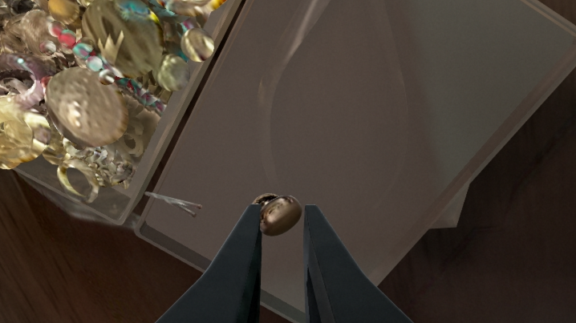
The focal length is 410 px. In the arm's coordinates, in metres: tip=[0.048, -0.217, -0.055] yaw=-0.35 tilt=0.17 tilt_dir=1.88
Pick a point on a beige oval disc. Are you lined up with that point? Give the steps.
Beige oval disc: at (98, 106)
Spot straight below the gripper: (293, 151)
Error right in the picture ≈ -0.060 m
Error up in the picture ≈ 0.022 m
Picture right, in the arm's axes = (cos(yaw), sin(yaw)) = (cos(-0.35), sin(-0.35)) = (0.939, -0.343)
Picture up, in the arm's axes = (-sin(yaw), cos(yaw)) = (0.343, 0.939)
Move = error right × picture right + error up × picture up = -0.060 × (0.939, -0.343) + 0.022 × (0.343, 0.939) = (-0.049, 0.041) m
New position = tip + move = (0.048, -0.217) + (-0.049, 0.041) = (-0.001, -0.176) m
Distance to move = √((-0.049)² + 0.041²) = 0.064 m
Lined up (within 0.02 m)? 0.064 ≥ 0.02, so no
